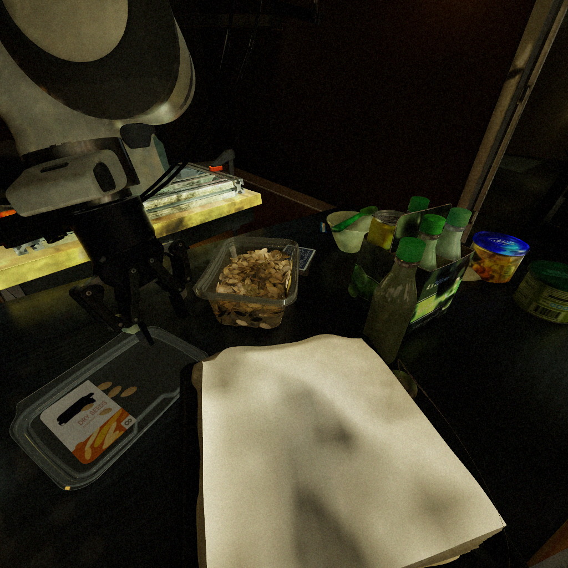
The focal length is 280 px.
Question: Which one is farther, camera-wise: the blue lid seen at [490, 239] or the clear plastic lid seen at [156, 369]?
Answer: blue lid

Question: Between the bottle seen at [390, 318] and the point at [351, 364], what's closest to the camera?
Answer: point at [351, 364]

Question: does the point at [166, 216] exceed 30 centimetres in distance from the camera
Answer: Yes.

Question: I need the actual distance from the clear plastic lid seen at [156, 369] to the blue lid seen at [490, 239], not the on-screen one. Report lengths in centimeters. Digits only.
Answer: 60.7

